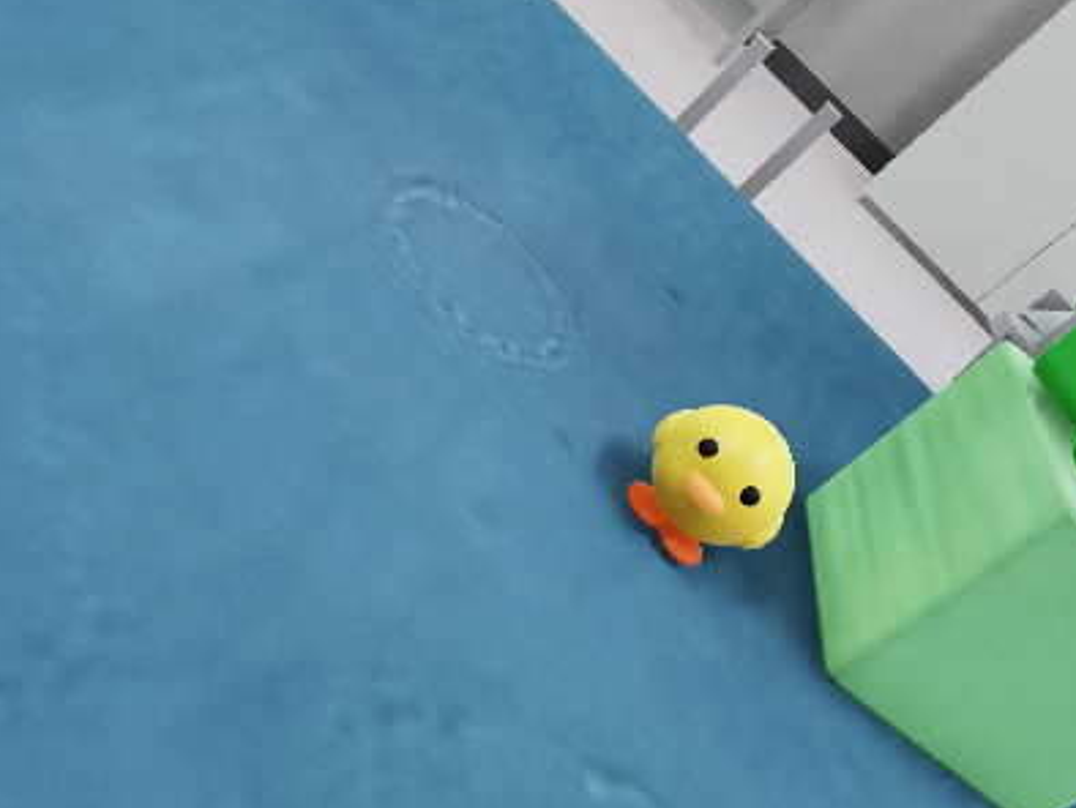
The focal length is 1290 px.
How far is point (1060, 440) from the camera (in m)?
0.290
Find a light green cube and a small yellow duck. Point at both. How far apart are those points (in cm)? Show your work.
Light green cube: at (1025, 670), depth: about 28.7 cm
Small yellow duck: at (738, 484), depth: about 28.2 cm
Offset across the image: about 7.8 cm
Depth offset = 28.7 - 28.2 = 0.5 cm
Total distance = sqrt(offset across the image^2 + depth offset^2) = sqrt(7.8^2 + 0.5^2) = 7.8 cm
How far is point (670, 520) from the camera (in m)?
0.296
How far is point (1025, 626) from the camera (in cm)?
28.1
